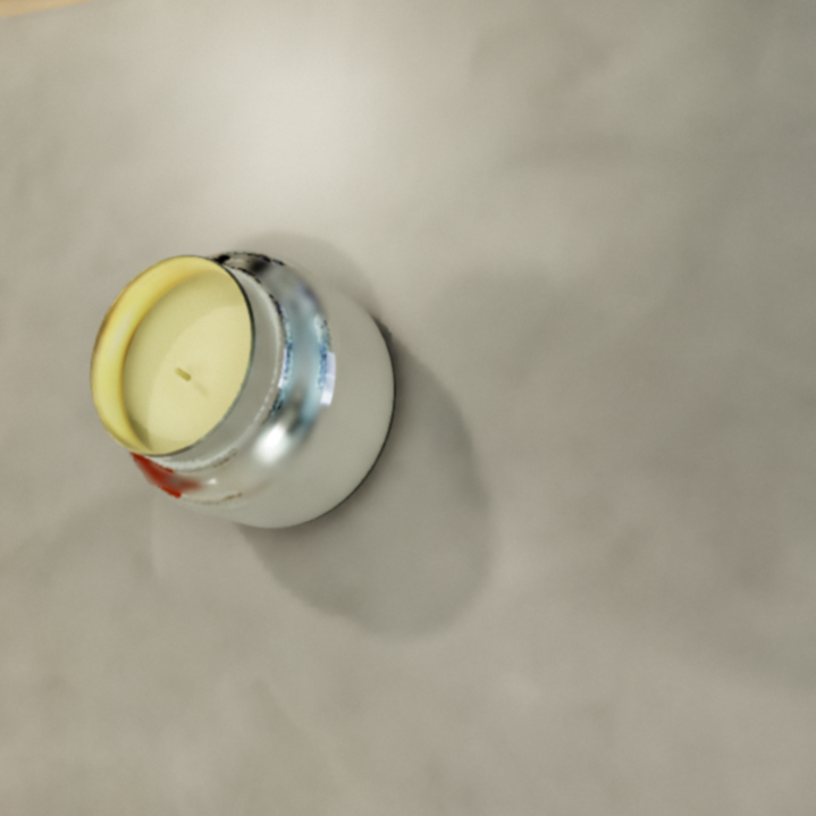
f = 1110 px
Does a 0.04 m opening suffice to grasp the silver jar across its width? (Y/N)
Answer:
N
